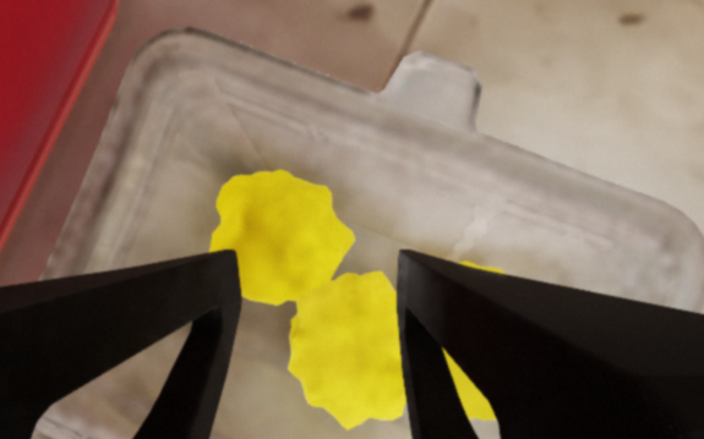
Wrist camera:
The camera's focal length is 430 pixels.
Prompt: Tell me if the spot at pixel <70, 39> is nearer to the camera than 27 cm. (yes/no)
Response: yes

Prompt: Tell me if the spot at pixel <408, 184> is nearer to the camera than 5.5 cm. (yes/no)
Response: no

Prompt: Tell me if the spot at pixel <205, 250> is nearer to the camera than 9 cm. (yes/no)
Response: no

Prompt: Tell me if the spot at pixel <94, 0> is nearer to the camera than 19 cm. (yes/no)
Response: yes

